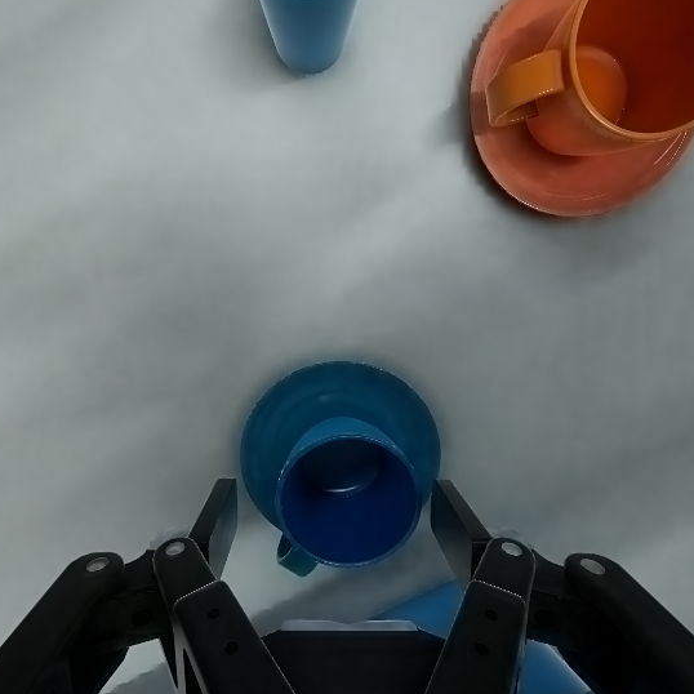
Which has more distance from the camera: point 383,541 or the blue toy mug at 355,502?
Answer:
blue toy mug at 355,502
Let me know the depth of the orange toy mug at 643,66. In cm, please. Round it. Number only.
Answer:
16
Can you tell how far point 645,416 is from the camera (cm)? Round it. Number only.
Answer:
20
